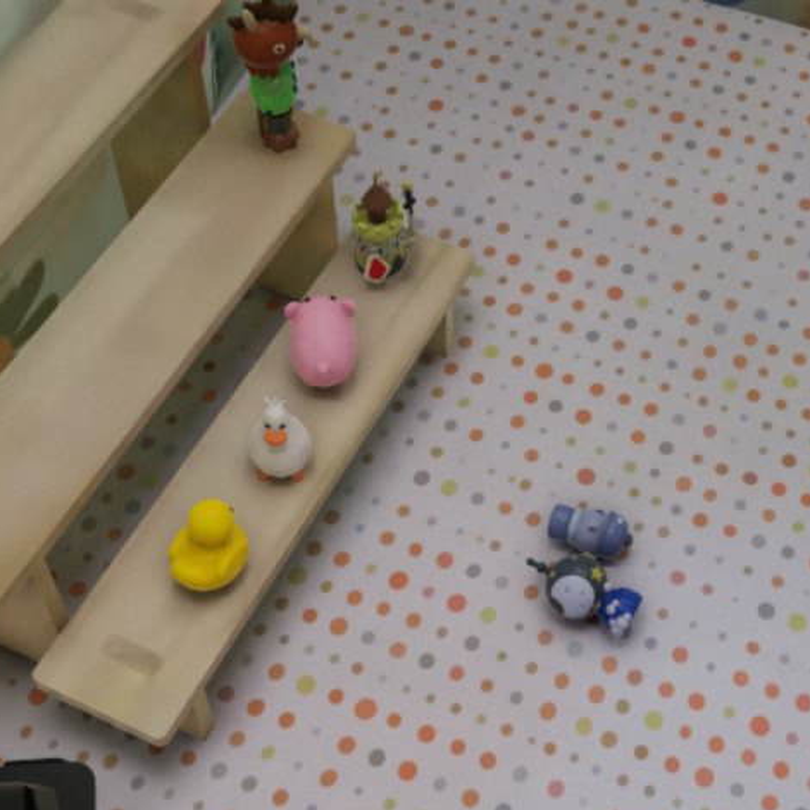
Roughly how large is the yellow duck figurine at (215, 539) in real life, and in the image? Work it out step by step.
Physical span ≈ 3.7 cm
Edges: (189, 587), (232, 510)
Span in pixels = √((232 − 189)² + (587 − 510)²) = 88 px
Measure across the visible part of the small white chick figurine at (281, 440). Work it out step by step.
Physical span ≈ 2.7 cm
Edges: (250, 440), (309, 440)
Span in pixels = 309 − 250 = 59 px
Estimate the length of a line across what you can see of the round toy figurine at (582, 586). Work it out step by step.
Physical span ≈ 3.0 cm
Edges: (560, 614), (601, 564)
Span in pixels = √((601 − 560)² + (614 − 564)²) = 65 px
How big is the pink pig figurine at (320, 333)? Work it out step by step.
Physical span ≈ 4.3 cm
Edges: (320, 296), (320, 385)
Span in pixels = 385 − 296 = 89 px
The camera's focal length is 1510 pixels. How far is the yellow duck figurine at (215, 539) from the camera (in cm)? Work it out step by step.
Depth = focal length × physical span / span in pixels = 1510 × 3.7 / 88 = 63.5 cm
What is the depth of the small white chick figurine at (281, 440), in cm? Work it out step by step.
Depth = focal length × physical span / span in pixels = 1510 × 2.7 / 59 = 69.1 cm
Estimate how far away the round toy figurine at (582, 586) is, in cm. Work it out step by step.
Depth = focal length × physical span / span in pixels = 1510 × 3.0 / 65 = 69.7 cm
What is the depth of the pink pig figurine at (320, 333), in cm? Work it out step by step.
Depth = focal length × physical span / span in pixels = 1510 × 4.3 / 89 = 73.0 cm
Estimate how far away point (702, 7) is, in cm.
98.2
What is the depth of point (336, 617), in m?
0.718
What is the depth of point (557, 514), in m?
0.734
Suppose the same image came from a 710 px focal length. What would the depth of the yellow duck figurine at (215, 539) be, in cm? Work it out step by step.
Depth = focal length × physical span / span in pixels = 710 × 3.7 / 88 = 29.9 cm
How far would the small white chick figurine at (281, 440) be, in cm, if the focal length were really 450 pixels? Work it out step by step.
Depth = focal length × physical span / span in pixels = 450 × 2.7 / 59 = 20.6 cm
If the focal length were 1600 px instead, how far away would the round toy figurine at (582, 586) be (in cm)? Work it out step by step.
Depth = focal length × physical span / span in pixels = 1600 × 3.0 / 65 = 73.8 cm
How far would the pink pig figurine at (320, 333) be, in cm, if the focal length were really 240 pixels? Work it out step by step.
Depth = focal length × physical span / span in pixels = 240 × 4.3 / 89 = 11.6 cm
